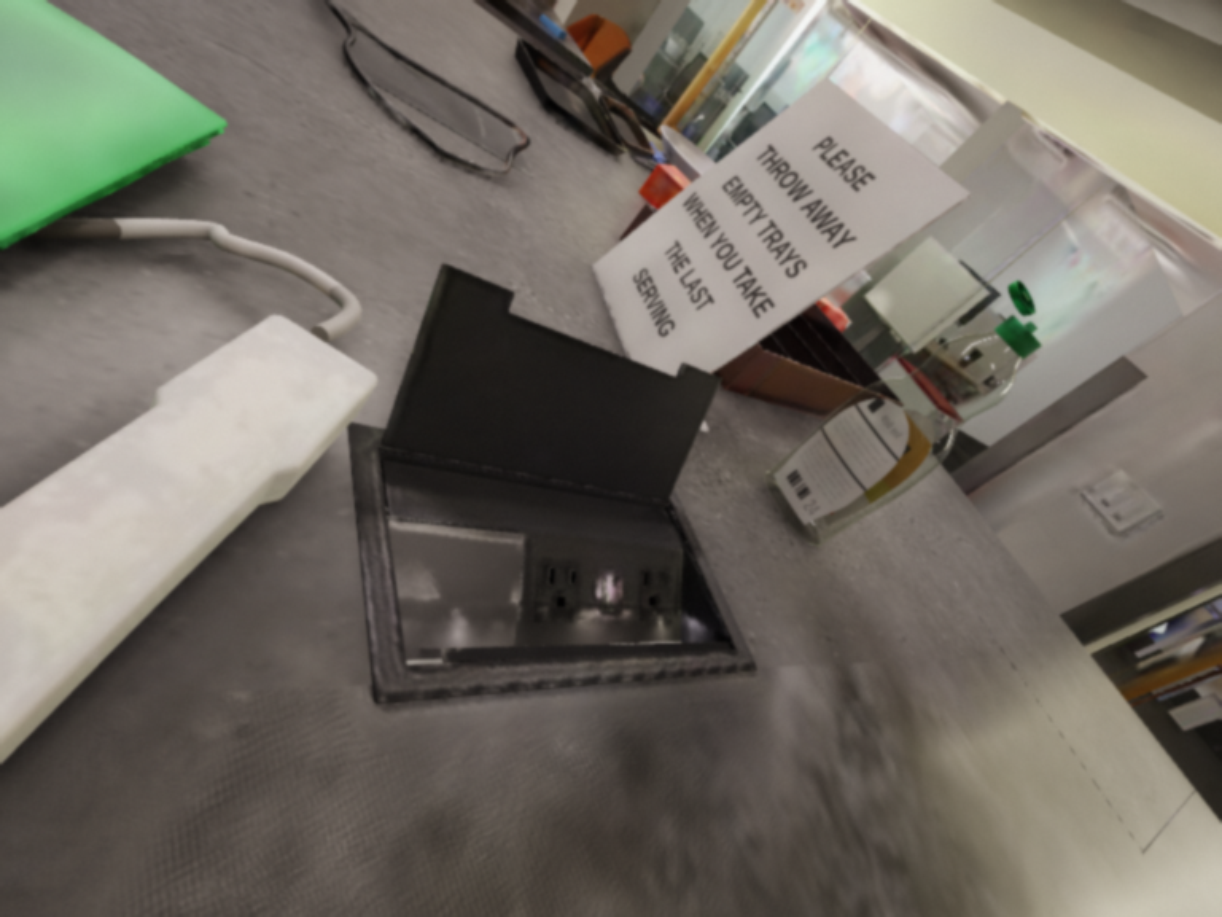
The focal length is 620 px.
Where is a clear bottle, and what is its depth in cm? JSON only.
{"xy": [853, 467], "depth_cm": 47.7}
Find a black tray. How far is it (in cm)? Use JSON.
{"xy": [573, 109], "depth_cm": 102.1}
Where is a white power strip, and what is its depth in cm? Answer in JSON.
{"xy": [139, 500], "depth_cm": 17.6}
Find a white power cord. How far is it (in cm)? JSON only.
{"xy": [291, 263], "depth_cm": 29.5}
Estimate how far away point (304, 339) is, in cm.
25.0
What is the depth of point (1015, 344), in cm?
42.1
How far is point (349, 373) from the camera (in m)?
0.253
